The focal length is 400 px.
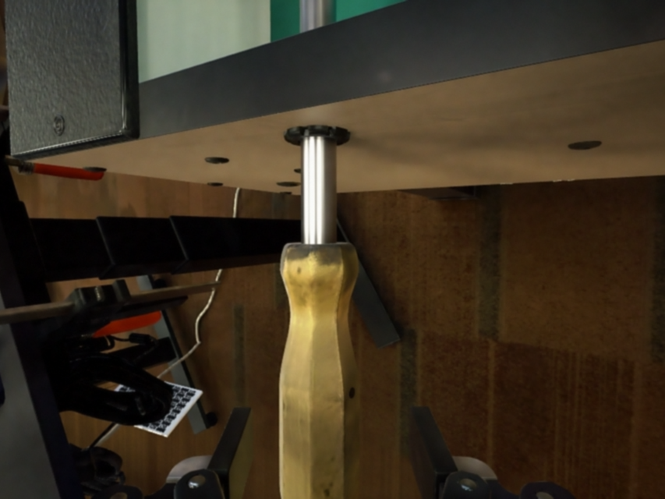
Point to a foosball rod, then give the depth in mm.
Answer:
(314,294), 163 mm

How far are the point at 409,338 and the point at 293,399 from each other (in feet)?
2.898

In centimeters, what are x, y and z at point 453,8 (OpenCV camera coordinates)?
(3.4, -6.7, 11.1)

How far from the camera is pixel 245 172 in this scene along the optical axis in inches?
11.61

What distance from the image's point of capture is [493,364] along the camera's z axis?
2.986 feet

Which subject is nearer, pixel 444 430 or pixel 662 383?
pixel 662 383

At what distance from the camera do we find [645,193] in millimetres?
760

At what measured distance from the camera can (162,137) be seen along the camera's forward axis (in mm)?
181

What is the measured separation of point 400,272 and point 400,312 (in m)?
0.102

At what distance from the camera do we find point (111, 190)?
1.639 metres

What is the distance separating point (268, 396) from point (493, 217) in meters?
0.857

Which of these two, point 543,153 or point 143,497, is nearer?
point 143,497

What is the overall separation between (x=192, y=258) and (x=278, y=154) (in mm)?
418

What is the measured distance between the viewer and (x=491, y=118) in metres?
0.151

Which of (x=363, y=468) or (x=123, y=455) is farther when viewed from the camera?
(x=123, y=455)

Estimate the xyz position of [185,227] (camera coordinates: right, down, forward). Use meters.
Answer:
(-0.230, -0.035, 0.615)

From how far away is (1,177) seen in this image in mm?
446

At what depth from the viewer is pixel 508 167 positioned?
0.894ft
